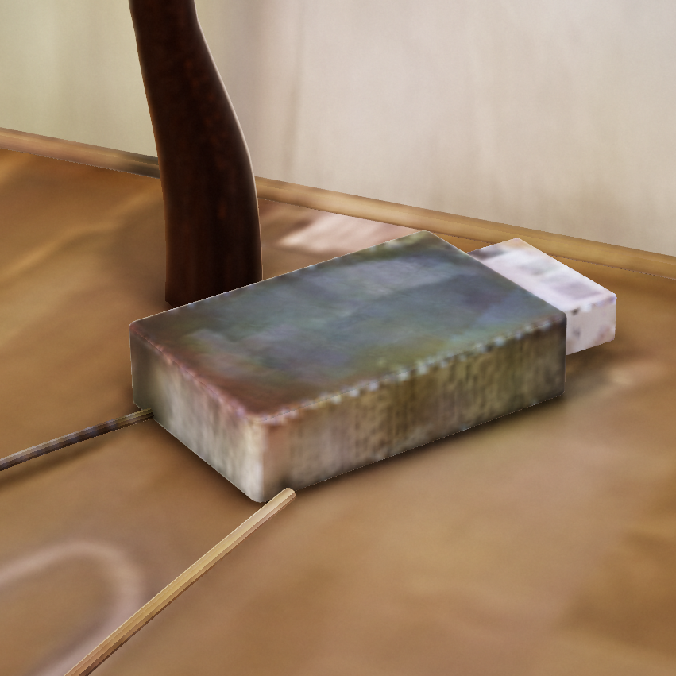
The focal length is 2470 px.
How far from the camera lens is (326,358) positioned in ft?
2.980

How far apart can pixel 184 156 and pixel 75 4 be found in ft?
0.589

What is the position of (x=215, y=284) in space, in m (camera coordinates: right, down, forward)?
(-0.050, -0.022, 1.016)

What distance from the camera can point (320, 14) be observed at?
1081 mm

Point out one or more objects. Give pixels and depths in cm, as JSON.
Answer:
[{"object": "adapter", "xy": [318, 393], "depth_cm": 88.3}]

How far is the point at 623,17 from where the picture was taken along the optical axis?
1.013m

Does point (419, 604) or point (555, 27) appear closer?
point (419, 604)

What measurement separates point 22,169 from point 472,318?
0.317 meters

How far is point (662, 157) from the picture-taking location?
1.031m

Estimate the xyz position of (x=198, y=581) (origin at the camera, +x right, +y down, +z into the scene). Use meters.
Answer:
(-0.047, 0.082, 0.838)

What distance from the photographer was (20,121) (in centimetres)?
118.5

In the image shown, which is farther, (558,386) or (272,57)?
(272,57)

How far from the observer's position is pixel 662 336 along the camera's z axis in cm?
100.2

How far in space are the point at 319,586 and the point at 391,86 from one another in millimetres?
315

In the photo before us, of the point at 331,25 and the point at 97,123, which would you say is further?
the point at 97,123

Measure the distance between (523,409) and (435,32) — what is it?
0.196 metres

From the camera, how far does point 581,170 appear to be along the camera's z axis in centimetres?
105.1

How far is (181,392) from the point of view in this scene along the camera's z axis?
2.988 ft
